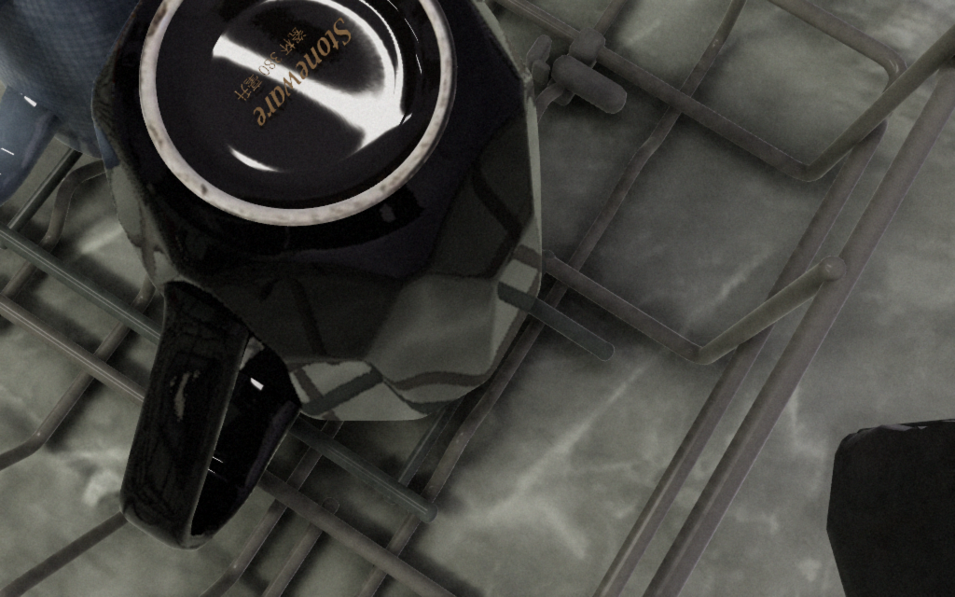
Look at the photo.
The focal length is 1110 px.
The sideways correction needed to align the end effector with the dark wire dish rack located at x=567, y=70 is 3.1 cm to the right.
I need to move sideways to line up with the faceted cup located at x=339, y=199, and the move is 1.3 cm to the left.
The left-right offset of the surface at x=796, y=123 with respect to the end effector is 9.4 cm to the right.
